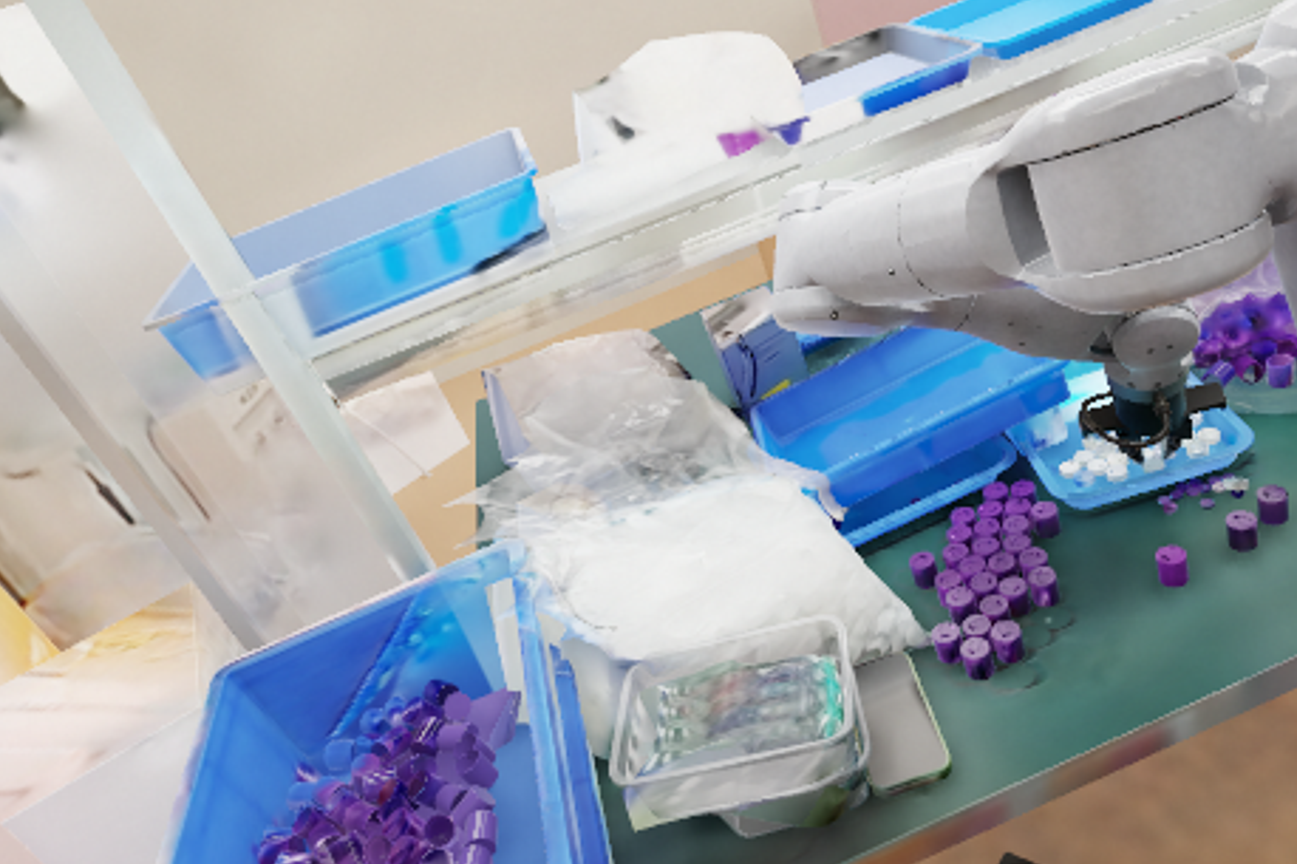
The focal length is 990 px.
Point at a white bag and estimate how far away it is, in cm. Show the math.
Position in the image: (683, 120)
Edges: (580, 150), (786, 57)
Size in pixels = √((786 − 580)² + (150 − 57)²) = 226 px
Actual size ≈ 25.2 cm
Depth = focal length × actual size ÷ size in pixels = 990 × 25.2 ÷ 226 = 110.4 cm
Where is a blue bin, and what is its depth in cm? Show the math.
Position in the image: (420, 233)
Edges: (167, 341), (534, 190)
Size in pixels = √((534 − 167)² + (341 − 190)²) = 397 px
Actual size ≈ 37.5 cm
Depth = focal length × actual size ÷ size in pixels = 990 × 37.5 ÷ 397 = 93.5 cm
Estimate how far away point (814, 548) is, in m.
1.006
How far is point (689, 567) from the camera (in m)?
0.981
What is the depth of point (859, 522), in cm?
119.7
